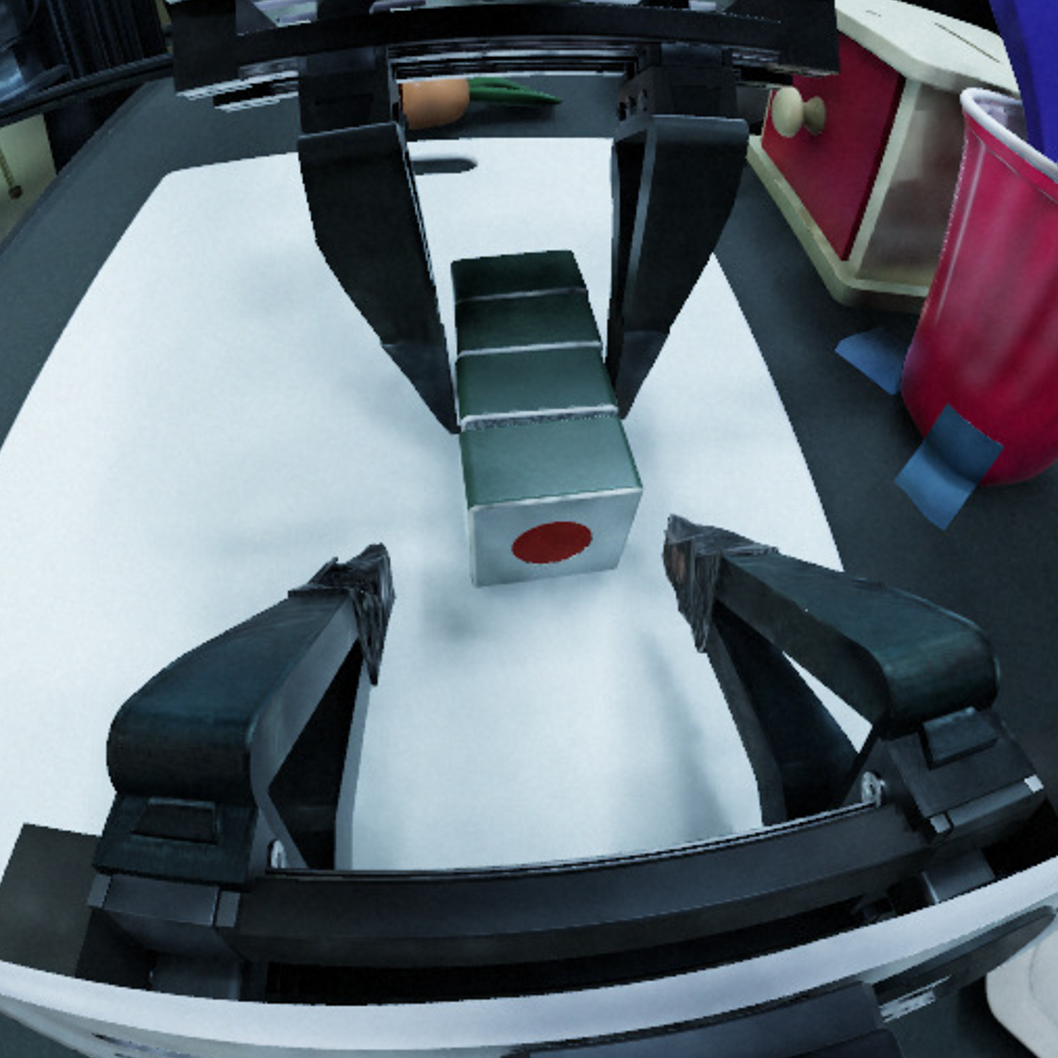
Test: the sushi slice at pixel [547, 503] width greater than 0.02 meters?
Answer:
yep
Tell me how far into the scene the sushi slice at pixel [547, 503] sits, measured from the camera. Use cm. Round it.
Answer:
Its depth is about 13 centimeters.
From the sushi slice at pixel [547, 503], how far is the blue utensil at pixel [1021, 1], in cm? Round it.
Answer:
roughly 21 centimeters
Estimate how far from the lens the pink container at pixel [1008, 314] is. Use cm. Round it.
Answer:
It's 13 centimeters away.
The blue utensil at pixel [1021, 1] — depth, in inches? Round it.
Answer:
4 inches, roughly.
